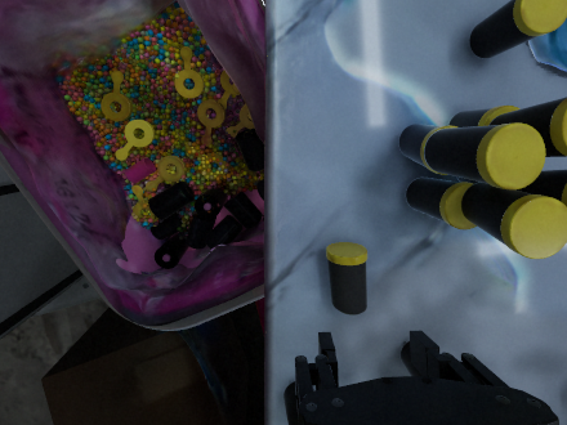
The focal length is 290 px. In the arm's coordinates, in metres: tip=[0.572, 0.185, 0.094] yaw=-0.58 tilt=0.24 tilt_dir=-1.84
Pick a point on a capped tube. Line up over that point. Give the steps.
Capped tube: at (343, 268)
Spot straight below the gripper: (347, 299)
Error right in the image ≈ -0.003 m
Error up in the image ≈ 0.025 m
Image right, in the arm's axes = (cos(yaw), sin(yaw)) = (cos(-0.58), sin(-0.58)) = (0.836, -0.548)
Image up, in the arm's axes = (-sin(yaw), cos(yaw)) = (0.548, 0.836)
Move = error right × image right + error up × image up = -0.003 × (0.836, -0.548) + 0.025 × (0.548, 0.836) = (0.011, 0.023) m
Goal = tip + move = (0.572, 0.185) + (0.011, 0.023) = (0.583, 0.208) m
Length of the move = √(0.011² + 0.023²) = 0.025 m
Lined up already (within 0.02 m)? 0.025 ≥ 0.02, so no
